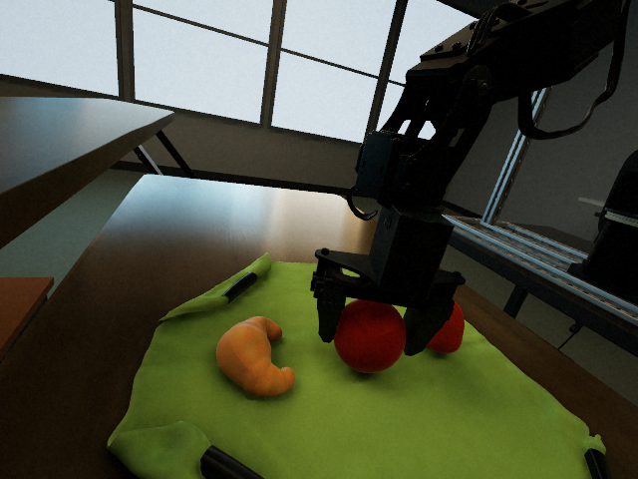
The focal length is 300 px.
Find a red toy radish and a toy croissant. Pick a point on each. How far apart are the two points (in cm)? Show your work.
Red toy radish: pixel (374, 348), depth ≈ 19.0 cm
Toy croissant: pixel (251, 348), depth ≈ 18.4 cm
Gap across the image ≈ 7.7 cm
Depth gap = 19.0 - 18.4 = 0.6 cm
Distance = √(gap across the image² + depth gap²) = √(7.7² + 0.6²) = 7.7 cm
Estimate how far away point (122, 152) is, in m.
0.205
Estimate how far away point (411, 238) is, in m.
0.152
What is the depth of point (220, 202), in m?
0.526
